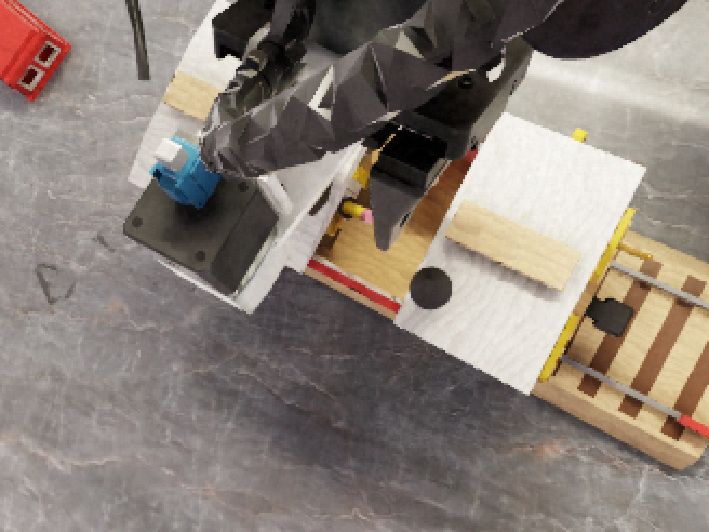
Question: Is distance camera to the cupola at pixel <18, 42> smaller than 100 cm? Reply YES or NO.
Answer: YES

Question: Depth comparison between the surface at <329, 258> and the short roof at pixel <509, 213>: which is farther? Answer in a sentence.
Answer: Depth comparison of the surface at <329, 258> and the short roof at pixel <509, 213>: the farther is the surface at <329, 258>.

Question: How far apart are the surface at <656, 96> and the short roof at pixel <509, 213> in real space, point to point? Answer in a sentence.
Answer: distance from the surface at <656, 96> to the short roof at pixel <509, 213> is roughly 23.8 cm

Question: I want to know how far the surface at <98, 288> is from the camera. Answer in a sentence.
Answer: The surface at <98, 288> has a depth from the camera of 59.6 cm.

